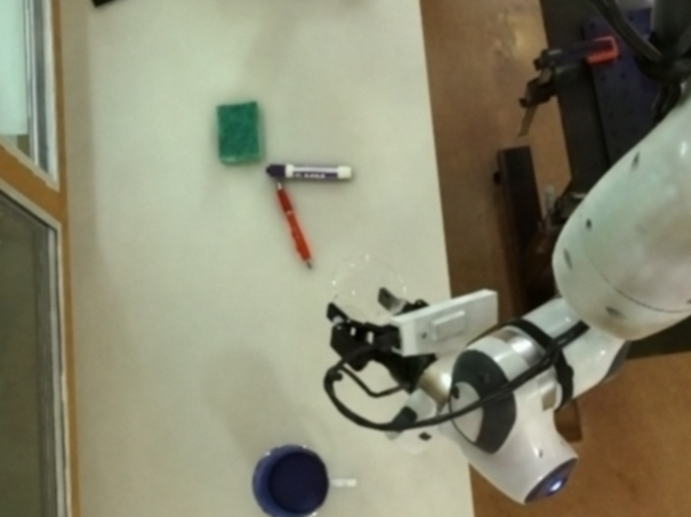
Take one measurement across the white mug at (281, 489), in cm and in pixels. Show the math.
Real span ≈ 9.8 cm
Endpoints: (259, 506), (323, 460)
Span in the image = √((323 − 259)² + (506 − 460)²) = 79 px
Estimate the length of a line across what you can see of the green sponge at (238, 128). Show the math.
Real span ≈ 8.4 cm
Endpoints: (237, 103), (240, 161)
Span in the image = √((240 − 237)² + (161 − 103)²) = 58 px
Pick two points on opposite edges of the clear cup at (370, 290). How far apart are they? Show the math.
Real span ≈ 9.3 cm
Endpoints: (332, 277), (405, 302)
Span in the image = √((405 − 332)² + (302 − 277)²) = 77 px
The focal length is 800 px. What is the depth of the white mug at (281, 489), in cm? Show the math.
Depth = focal length × real span / span in the image = 800 × 9.8 / 79 = 99.2 cm
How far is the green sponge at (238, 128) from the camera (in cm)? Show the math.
Depth = focal length × real span / span in the image = 800 × 8.4 / 58 = 115.9 cm
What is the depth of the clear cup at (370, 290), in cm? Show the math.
Depth = focal length × real span / span in the image = 800 × 9.3 / 77 = 96.6 cm
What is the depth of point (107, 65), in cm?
119.0
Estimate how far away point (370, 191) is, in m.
1.14
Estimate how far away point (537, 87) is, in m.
1.10
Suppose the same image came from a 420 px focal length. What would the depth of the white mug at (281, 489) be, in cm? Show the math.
Depth = focal length × real span / span in the image = 420 × 9.8 / 79 = 52.1 cm
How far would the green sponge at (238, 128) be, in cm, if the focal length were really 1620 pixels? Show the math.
Depth = focal length × real span / span in the image = 1620 × 8.4 / 58 = 234.6 cm
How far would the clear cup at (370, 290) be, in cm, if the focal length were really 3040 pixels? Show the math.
Depth = focal length × real span / span in the image = 3040 × 9.3 / 77 = 367.2 cm
